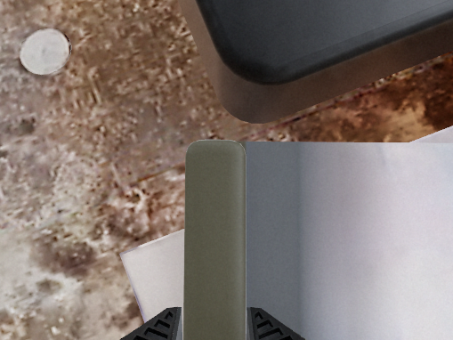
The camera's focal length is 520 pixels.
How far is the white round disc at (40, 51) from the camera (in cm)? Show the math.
Real size ≈ 9.3 cm
Opposite edges: (19, 51), (71, 51)
Size in the image = 71 - 19 = 52 px
Depth = focal length · real size / size in the image = 520 · 9.3 / 52 = 93.0 cm
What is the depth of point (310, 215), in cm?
17.0
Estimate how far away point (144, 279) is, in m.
0.173
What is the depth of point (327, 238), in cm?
16.9
